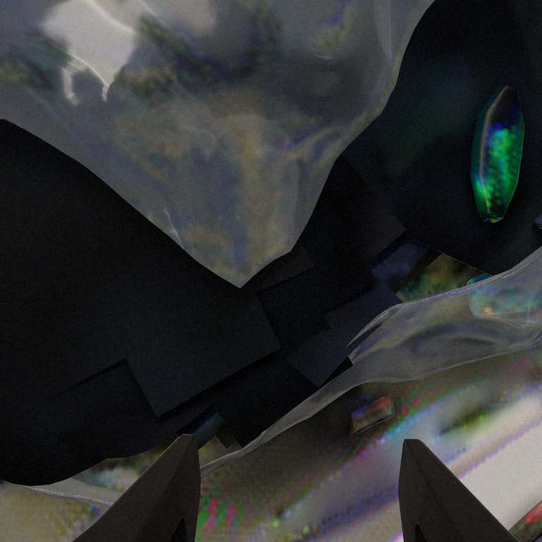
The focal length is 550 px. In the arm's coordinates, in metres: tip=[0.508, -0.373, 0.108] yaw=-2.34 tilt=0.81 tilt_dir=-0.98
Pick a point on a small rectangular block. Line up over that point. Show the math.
Small rectangular block: at (368, 412)
Spot straight below the gripper: (239, 457)
Offset right in the image ≈ 0.050 m
Offset up in the image ≈ 0.018 m
Image right, in the arm's axes = (cos(yaw), sin(yaw)) = (cos(-2.34), sin(-2.34)) = (-0.696, -0.718)
Image up, in the arm's axes = (-sin(yaw), cos(yaw)) = (0.718, -0.696)
Move = offset right * image right + offset up * image up = 0.050 * (-0.696, -0.718) + 0.018 * (0.718, -0.696) = (-0.022, -0.048) m
New position = tip + move = (0.508, -0.373) + (-0.022, -0.048) = (0.486, -0.421) m
Distance to move = sqrt((-0.022)^2 + (-0.048)^2) = 0.053 m
Already lined up (within 0.02 m)? 0.053 >= 0.02, so no
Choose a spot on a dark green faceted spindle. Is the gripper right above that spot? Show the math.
Dark green faceted spindle: at (495, 135)
Spot straight below the gripper: (239, 457)
Offset right in the image ≈ 0.095 m
Offset up in the image ≈ 0.127 m
Image right, in the arm's axes = (cos(yaw), sin(yaw)) = (cos(-2.34), sin(-2.34)) = (-0.696, -0.718)
Image up, in the arm's axes = (-sin(yaw), cos(yaw)) = (0.718, -0.696)
Move = offset right * image right + offset up * image up = 0.095 * (-0.696, -0.718) + 0.127 * (0.718, -0.696) = (0.025, -0.157) m
New position = tip + move = (0.508, -0.373) + (0.025, -0.157) = (0.533, -0.530) m
Distance to move = sqrt(0.025^2 + (-0.157)^2) = 0.159 m
Lined up (within 0.02 m)? 0.159 >= 0.02, so no
